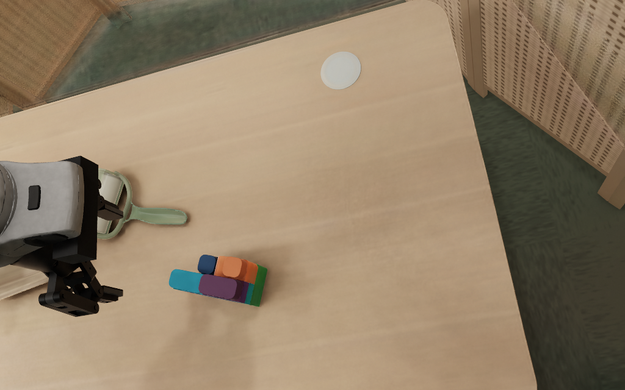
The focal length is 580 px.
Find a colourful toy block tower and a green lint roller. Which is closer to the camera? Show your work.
Colourful toy block tower: pixel (224, 281), depth: about 84.7 cm
Green lint roller: pixel (110, 187), depth: about 102.4 cm
Compare the depths: 84.7 < 102.4
Closer to the camera: colourful toy block tower
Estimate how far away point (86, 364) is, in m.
0.987
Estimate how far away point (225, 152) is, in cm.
102.0
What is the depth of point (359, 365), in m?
0.854
